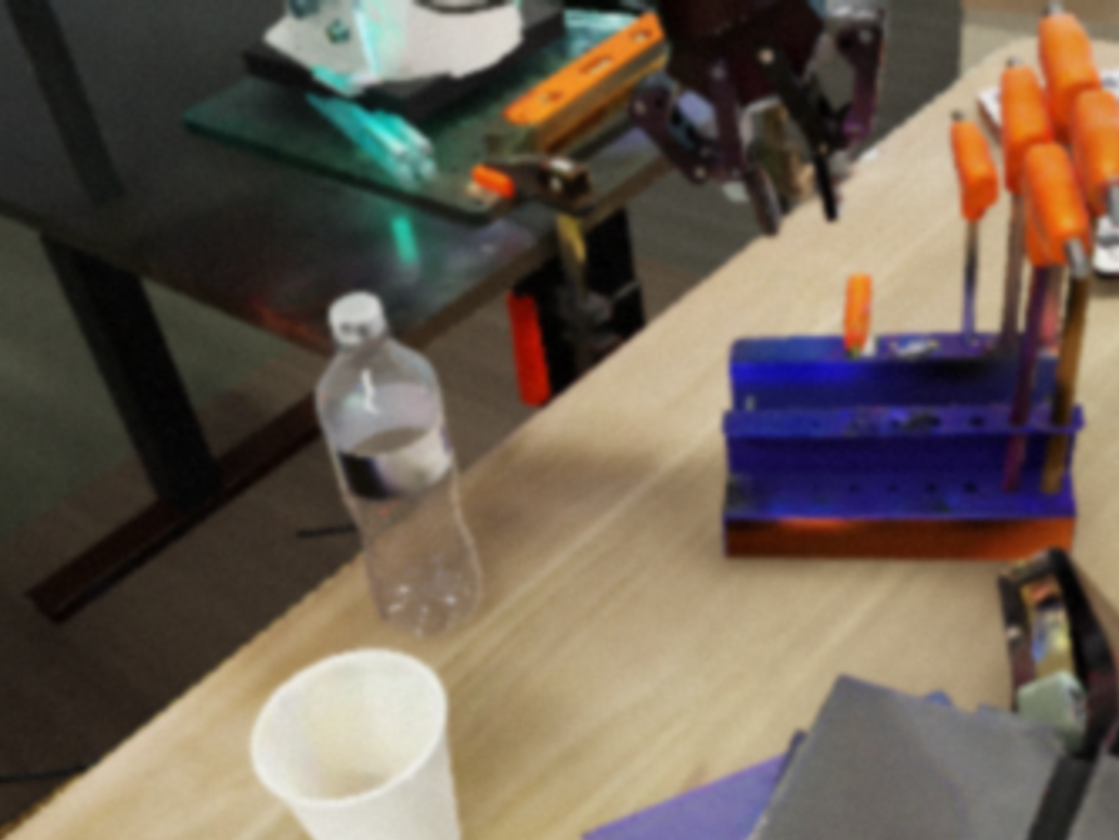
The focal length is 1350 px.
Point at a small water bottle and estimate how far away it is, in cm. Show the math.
Location: (411, 576)
Opposite edges: (342, 495), (456, 466)
Size in pixels = √((456 - 342)² + (495 - 466)²) = 118 px
Physical size ≈ 6.3 cm
Distance = focal length · physical size / size in pixels = 1350 · 6.3 / 118 = 72.1 cm
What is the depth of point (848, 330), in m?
0.735
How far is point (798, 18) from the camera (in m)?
0.652
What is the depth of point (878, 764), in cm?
52.3
